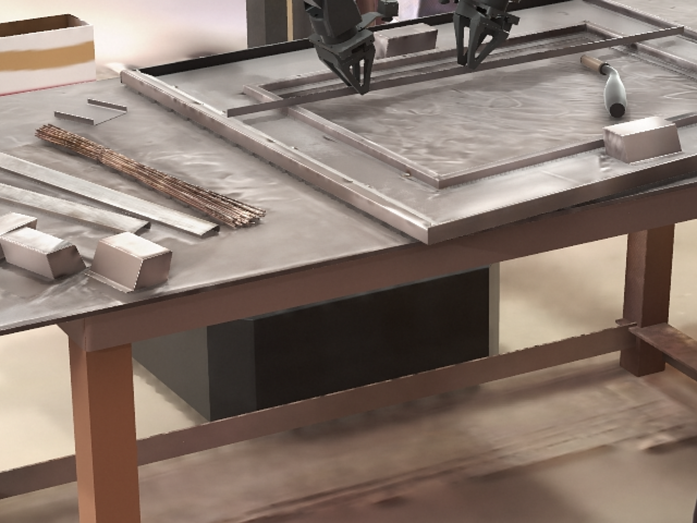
distance camera the small metal box @ column 51, row 253
Round it. Use a full sentence. -> Judging by eye, the small metal box @ column 51, row 253 is 3.1 metres from the camera.
Which of the spot at column 46, row 234 and the spot at column 343, row 45 is at the greater distance from the camera? Use a full sentence. -> Out of the spot at column 46, row 234 and the spot at column 343, row 45, the one further from the camera is the spot at column 343, row 45.
How far is the spot at column 184, row 89 to the small steel bracket @ column 92, row 117? Round it. Use a full sentence. -> A string stretched from the spot at column 184, row 89 to the small steel bracket @ column 92, row 117 would measure 0.2 metres.
If you stretched a string from the small metal box @ column 51, row 253 straight to the long silver metal strip @ column 389, row 83, how long would it be? Round it. Use a full sentence. -> A string stretched from the small metal box @ column 51, row 253 to the long silver metal strip @ column 389, row 83 would measure 0.9 metres.
